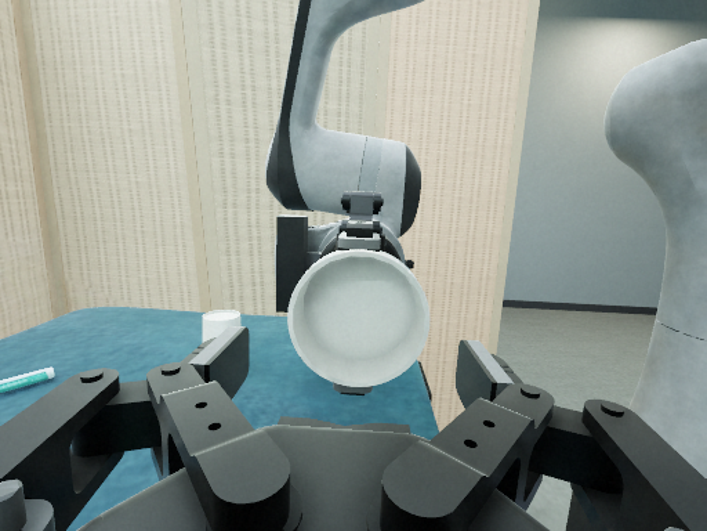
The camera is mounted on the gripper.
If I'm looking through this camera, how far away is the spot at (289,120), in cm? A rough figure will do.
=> 37 centimeters
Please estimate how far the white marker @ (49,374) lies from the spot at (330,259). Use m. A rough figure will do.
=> 0.52 meters
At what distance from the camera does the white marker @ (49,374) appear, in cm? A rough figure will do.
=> 48 centimeters
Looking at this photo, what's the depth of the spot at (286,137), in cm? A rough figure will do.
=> 38 centimeters
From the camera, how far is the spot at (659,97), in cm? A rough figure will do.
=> 30 centimeters
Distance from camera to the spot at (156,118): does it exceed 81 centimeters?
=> yep
